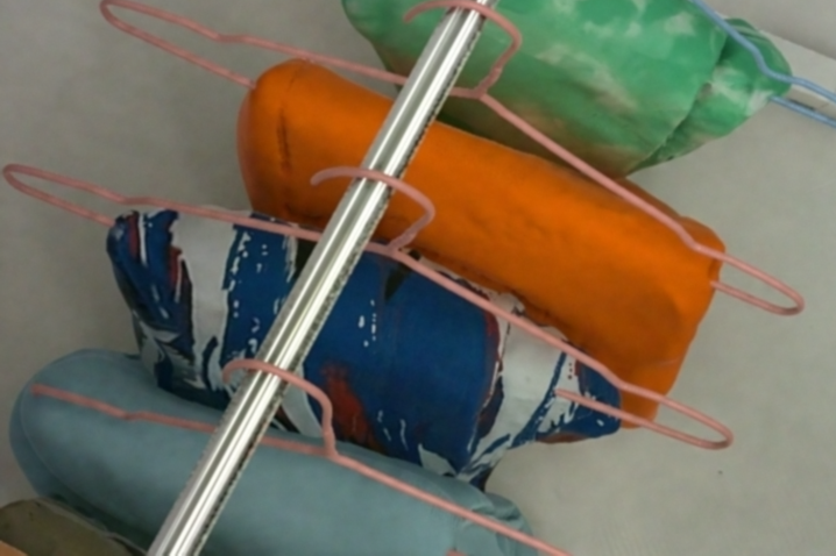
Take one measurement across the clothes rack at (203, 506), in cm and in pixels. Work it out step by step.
Physical size: about 1.9 cm
Edge pixels: (199, 458), (238, 480)
Size in the image = sqrt((238 - 199)^2 + (480 - 458)^2) = 45 px
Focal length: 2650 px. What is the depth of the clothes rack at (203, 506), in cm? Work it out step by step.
Depth = focal length * physical size / size in the image = 2650 * 1.9 / 45 = 111.9 cm
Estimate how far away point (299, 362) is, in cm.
114.9
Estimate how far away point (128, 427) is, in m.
1.36
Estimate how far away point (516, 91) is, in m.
1.46
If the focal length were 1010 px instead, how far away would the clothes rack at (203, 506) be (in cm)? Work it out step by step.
Depth = focal length * physical size / size in the image = 1010 * 1.9 / 45 = 42.6 cm
